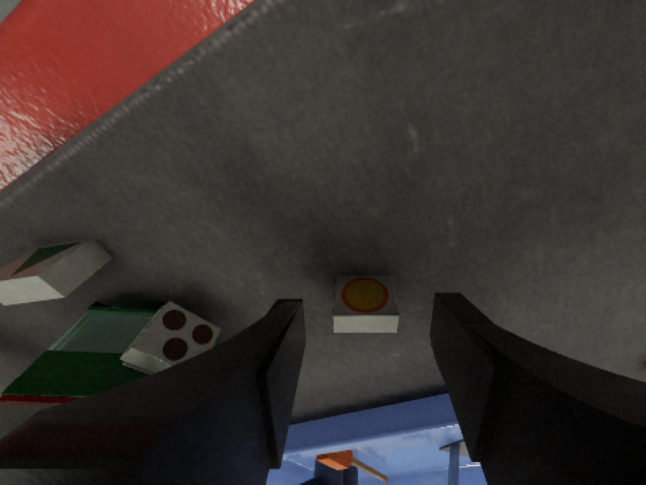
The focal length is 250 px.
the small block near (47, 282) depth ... 116 millimetres
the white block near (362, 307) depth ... 114 millimetres
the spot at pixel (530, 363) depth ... 47 millimetres
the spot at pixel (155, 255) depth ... 137 millimetres
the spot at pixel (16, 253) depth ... 146 millimetres
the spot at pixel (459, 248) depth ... 114 millimetres
